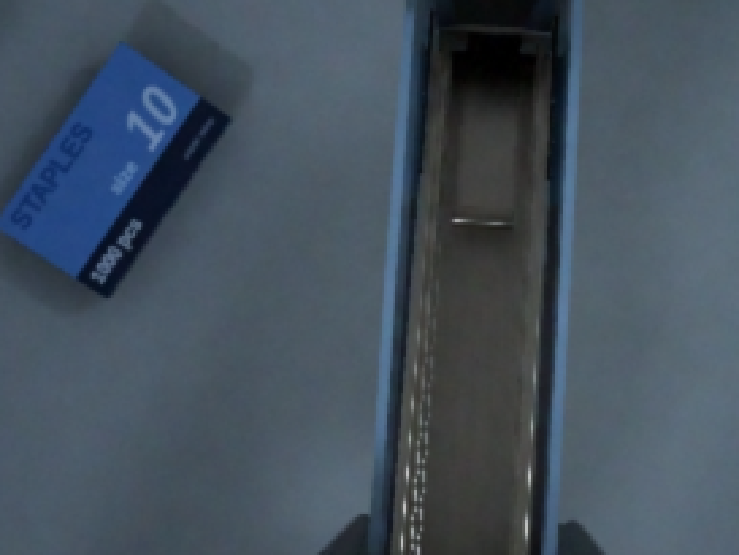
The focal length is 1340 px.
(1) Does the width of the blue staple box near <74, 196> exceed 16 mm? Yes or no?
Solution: yes
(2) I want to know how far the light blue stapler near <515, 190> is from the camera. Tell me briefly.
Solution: 146 mm, roughly.
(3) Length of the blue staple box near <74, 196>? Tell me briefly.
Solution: Approximately 48 mm.
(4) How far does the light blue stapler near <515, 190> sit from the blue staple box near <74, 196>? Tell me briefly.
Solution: Around 178 mm, point to point.
